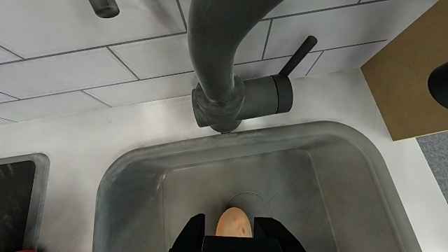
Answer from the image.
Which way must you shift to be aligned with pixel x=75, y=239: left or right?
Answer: left
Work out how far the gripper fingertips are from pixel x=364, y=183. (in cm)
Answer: 12
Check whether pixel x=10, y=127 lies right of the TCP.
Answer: Nope
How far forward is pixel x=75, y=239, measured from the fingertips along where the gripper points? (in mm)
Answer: 9
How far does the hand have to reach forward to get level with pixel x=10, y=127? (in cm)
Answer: 4
